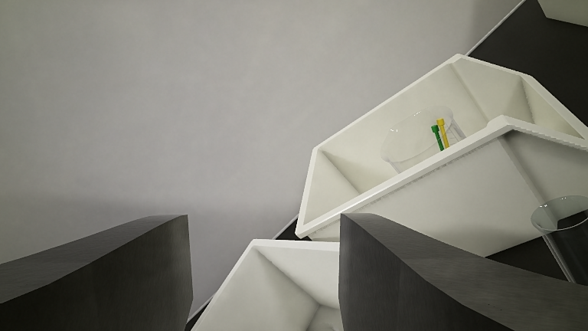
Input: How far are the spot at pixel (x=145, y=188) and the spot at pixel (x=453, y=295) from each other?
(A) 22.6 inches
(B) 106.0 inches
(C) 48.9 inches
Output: (A)
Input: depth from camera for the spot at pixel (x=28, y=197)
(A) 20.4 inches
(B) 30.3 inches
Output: (A)
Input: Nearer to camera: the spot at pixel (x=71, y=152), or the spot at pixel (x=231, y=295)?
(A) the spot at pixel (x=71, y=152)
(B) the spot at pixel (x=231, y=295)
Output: (B)
